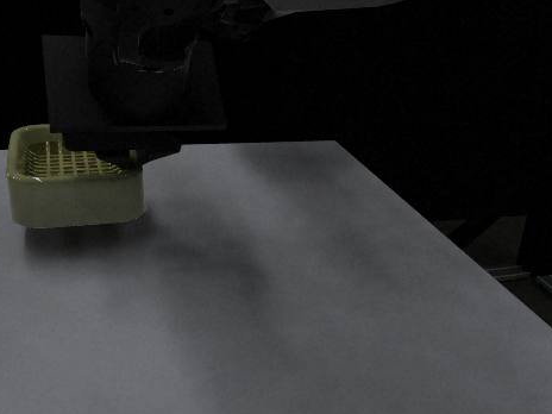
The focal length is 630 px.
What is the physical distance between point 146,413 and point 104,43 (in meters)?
0.19

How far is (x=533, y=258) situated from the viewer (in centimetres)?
167.5

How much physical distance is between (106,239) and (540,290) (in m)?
1.44

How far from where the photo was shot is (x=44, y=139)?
52.4 cm

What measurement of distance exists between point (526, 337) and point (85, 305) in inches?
10.78

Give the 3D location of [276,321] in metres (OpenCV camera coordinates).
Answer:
(0.001, 0.071, 0.389)

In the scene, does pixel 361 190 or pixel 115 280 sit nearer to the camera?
pixel 115 280

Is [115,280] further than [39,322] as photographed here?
Yes

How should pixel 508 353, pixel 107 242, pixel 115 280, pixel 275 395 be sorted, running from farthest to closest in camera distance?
1. pixel 107 242
2. pixel 115 280
3. pixel 508 353
4. pixel 275 395

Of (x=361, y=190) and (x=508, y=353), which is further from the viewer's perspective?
(x=361, y=190)

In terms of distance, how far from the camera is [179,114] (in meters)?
0.40

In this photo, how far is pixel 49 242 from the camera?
18.64 inches

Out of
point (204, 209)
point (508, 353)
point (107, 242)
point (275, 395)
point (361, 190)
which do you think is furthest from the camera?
point (361, 190)

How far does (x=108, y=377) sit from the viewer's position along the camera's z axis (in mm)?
336

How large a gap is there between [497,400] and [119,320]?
0.22 meters

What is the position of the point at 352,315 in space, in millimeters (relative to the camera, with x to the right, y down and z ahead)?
(49, 69, 398)

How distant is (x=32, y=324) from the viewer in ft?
1.24

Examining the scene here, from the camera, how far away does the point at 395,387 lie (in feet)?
1.09

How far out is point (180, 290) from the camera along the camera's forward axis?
0.42 m

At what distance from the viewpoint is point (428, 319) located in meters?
0.40

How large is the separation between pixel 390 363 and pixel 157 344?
0.13 m

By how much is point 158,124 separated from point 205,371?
15.2 centimetres

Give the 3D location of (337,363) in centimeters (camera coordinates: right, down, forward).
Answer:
(3.4, 8.8, 35.2)
